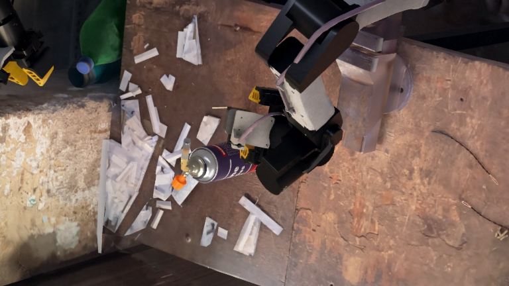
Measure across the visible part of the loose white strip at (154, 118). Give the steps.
Actual size ≈ 7.4 cm
Opposite edges: (149, 95), (158, 132)
Size in the image = √((158 - 149)² + (132 - 95)²) = 38 px
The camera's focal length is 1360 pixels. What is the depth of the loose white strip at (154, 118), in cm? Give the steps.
Depth = focal length · actual size / size in the image = 1360 · 7.4 / 38 = 264.8 cm
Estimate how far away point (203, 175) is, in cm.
232.7
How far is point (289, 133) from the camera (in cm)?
214.2
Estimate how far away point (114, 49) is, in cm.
262.1
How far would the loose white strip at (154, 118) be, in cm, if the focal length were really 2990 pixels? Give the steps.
Depth = focal length · actual size / size in the image = 2990 · 7.4 / 38 = 582.3 cm
